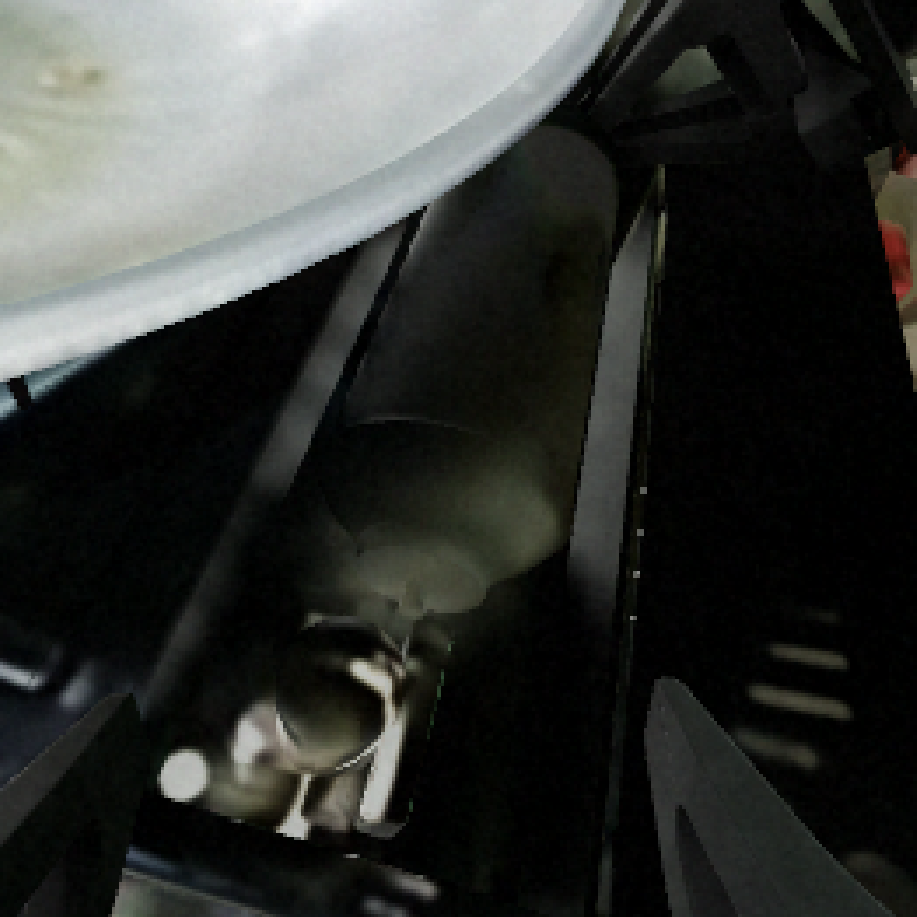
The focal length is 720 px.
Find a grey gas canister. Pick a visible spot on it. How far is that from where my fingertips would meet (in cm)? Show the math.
Where the fingertips would meet: at (394, 714), depth: about 10.5 cm
Grey gas canister: at (453, 484), depth: about 16.1 cm
Ahead = object depth - fingertip depth = 16.1 - 10.5 = 5.6 cm
Right of the fingertips: about 0.8 cm
Down from the fingertips: about -2.6 cm
Straight-line distance = sqrt(ahead^2 + right^2 + down^2) = sqrt(5.6^2 + 0.8^2 + (-2.6)^2) = 6.2 cm
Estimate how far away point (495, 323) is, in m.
0.182
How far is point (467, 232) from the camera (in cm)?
20.6
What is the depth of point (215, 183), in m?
0.164
